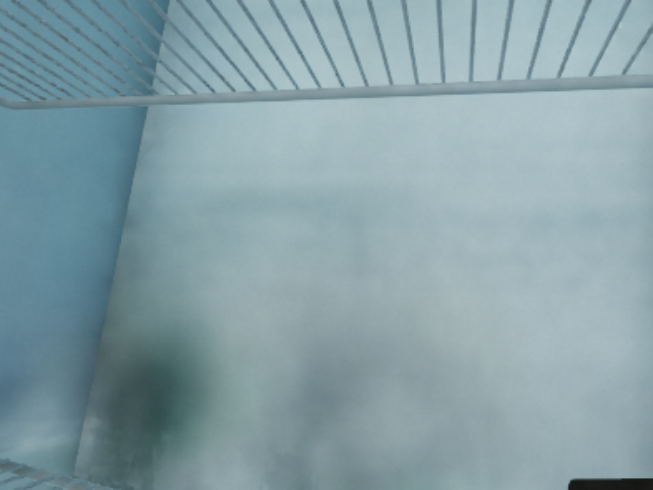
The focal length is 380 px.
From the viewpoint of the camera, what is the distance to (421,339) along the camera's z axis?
0.324 metres

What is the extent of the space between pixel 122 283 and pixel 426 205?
0.338 m

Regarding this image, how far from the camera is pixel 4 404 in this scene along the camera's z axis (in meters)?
0.353

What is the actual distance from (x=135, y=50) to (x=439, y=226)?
39.4 cm

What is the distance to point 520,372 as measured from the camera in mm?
292

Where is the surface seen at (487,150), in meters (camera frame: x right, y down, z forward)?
(0.147, -0.085, 0.341)

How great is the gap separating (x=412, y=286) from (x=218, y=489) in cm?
26.2

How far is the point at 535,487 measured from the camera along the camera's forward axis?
27.0cm

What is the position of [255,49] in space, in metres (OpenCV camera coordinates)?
(-0.077, -0.217, 0.454)

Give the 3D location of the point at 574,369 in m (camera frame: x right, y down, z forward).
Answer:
(0.196, 0.099, 0.279)

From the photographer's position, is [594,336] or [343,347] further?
[343,347]

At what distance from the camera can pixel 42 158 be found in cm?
37.9

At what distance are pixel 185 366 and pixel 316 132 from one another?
0.894 ft

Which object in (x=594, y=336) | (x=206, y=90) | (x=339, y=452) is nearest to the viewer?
(x=594, y=336)

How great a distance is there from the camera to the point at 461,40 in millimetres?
373

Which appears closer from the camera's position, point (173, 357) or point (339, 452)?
point (339, 452)

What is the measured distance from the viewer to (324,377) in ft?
1.132

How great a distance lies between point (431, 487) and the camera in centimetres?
29.5

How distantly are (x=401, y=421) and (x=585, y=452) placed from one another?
14.2cm

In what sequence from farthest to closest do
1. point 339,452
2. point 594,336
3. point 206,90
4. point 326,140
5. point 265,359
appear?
point 206,90, point 326,140, point 265,359, point 339,452, point 594,336

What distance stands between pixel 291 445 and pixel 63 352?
245 mm

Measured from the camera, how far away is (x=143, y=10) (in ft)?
1.567

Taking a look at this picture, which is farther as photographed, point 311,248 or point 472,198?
point 311,248
